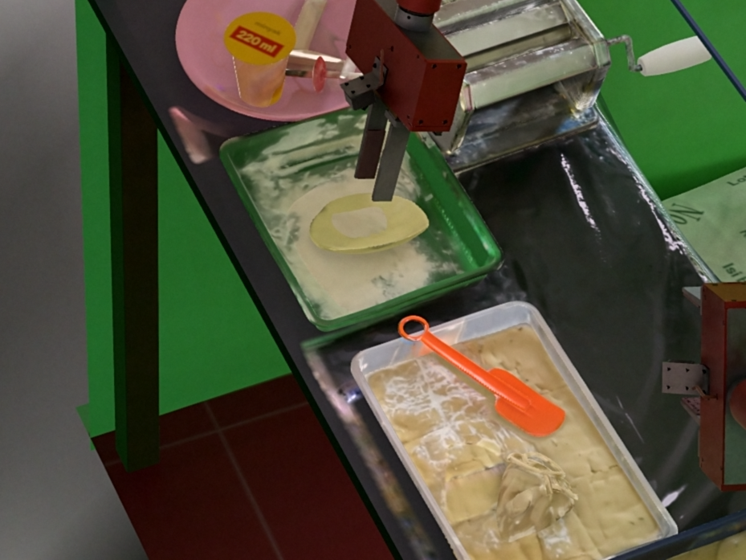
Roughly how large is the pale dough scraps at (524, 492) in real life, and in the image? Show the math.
True span ≈ 6.5 cm
Endpoints: (497, 503), (563, 478)
Span in pixels = √((563 − 497)² + (503 − 478)²) = 71 px
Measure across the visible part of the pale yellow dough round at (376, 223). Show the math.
True span ≈ 11.8 cm
Endpoints: (310, 223), (428, 223)
Span in pixels = 428 − 310 = 118 px
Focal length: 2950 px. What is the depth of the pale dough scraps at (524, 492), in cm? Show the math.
Depth = focal length × true span / span in pixels = 2950 × 6.5 / 71 = 270.1 cm
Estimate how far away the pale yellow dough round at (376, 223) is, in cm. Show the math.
Depth = focal length × true span / span in pixels = 2950 × 11.8 / 118 = 295.0 cm
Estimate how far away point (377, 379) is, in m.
2.786
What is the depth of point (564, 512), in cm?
268.1
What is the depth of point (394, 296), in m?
2.880
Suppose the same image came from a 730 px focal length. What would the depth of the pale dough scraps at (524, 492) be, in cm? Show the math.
Depth = focal length × true span / span in pixels = 730 × 6.5 / 71 = 66.8 cm
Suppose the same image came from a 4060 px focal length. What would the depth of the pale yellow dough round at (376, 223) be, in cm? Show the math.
Depth = focal length × true span / span in pixels = 4060 × 11.8 / 118 = 406.0 cm
